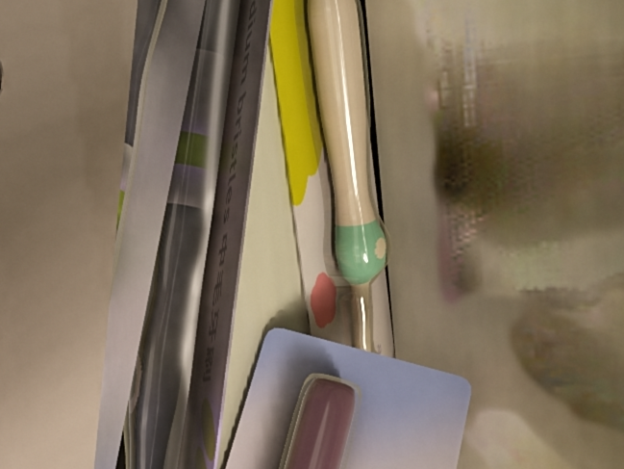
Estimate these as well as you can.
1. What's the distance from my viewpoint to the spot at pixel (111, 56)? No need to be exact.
7 inches
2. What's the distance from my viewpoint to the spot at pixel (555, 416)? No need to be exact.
13 inches
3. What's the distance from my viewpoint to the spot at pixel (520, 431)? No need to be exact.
13 inches
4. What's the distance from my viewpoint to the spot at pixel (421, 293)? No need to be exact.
13 inches
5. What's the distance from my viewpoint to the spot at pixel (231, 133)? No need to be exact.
9 inches
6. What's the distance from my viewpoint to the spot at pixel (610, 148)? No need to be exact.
12 inches
